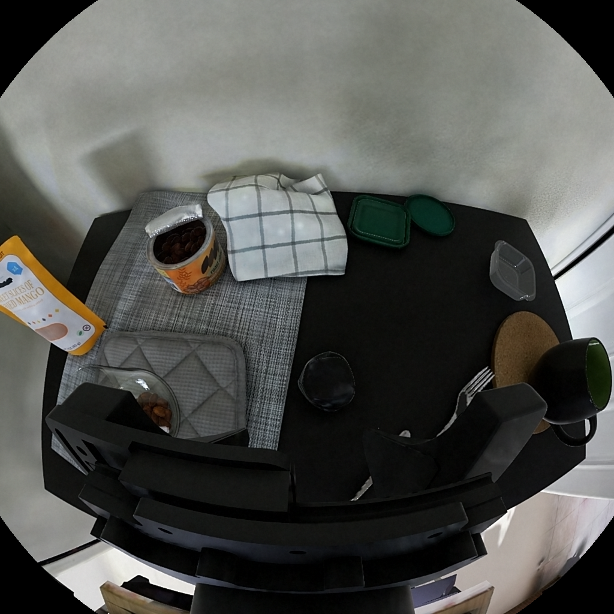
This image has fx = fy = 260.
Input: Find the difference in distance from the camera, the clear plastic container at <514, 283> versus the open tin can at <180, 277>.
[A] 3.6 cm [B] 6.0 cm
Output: B
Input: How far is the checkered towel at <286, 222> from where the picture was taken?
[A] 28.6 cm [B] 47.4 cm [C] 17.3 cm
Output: A
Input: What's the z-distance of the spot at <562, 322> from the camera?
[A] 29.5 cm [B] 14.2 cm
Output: A
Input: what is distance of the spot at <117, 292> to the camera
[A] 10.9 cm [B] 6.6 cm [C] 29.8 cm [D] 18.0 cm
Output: C
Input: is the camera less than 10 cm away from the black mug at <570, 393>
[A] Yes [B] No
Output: B
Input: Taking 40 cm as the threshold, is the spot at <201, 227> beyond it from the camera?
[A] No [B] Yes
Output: A
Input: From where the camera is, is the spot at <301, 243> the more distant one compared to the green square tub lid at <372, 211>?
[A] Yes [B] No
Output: B
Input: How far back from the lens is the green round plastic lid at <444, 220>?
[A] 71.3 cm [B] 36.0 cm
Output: B
